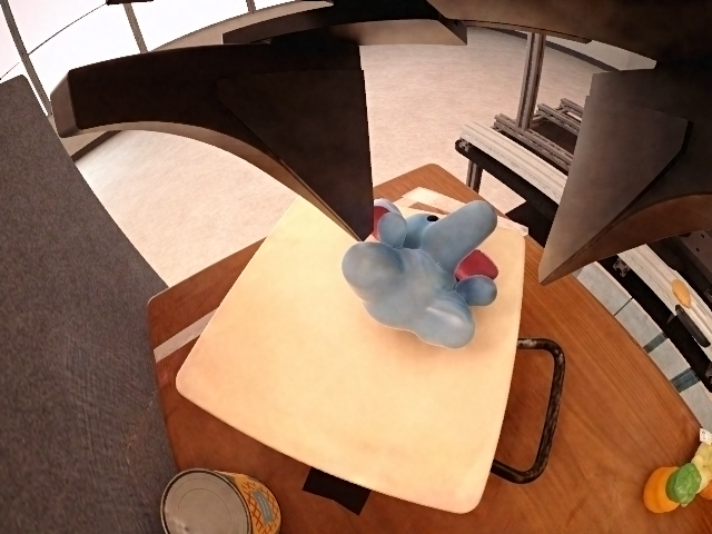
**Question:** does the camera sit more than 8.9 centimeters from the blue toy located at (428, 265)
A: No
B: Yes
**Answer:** B: Yes

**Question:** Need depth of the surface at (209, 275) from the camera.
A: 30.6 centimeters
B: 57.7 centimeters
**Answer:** A: 30.6 centimeters

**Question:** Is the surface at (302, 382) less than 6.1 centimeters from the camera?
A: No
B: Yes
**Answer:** A: No

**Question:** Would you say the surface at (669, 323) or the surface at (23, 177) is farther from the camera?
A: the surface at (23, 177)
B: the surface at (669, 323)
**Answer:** B: the surface at (669, 323)

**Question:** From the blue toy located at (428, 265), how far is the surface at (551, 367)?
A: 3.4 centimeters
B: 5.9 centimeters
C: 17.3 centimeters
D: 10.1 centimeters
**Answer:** C: 17.3 centimeters

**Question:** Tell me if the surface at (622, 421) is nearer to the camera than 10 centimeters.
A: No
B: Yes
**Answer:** A: No

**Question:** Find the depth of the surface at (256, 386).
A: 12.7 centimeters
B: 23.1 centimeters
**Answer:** A: 12.7 centimeters

